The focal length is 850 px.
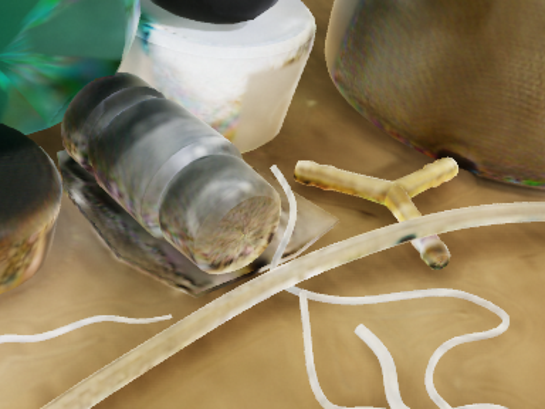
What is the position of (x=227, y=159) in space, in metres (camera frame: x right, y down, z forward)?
(-0.010, -0.010, 0.195)

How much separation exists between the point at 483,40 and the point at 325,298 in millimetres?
91

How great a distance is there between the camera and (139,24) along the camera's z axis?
0.222m

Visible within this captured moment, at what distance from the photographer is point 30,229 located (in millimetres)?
179

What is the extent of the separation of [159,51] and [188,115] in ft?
0.077

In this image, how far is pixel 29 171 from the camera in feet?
0.625

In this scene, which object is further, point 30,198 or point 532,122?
point 532,122

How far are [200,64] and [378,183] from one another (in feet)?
0.188

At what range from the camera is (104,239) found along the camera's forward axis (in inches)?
8.10

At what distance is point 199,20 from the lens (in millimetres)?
222

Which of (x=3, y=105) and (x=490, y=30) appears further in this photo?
(x=490, y=30)

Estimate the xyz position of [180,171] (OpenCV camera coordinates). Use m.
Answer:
(-0.021, -0.008, 0.192)

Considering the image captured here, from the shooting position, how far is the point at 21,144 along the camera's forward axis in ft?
0.649

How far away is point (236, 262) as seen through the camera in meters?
0.196

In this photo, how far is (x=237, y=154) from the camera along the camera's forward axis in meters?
0.205

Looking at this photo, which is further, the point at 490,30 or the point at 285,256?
the point at 490,30

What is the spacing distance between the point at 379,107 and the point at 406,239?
6.9 cm
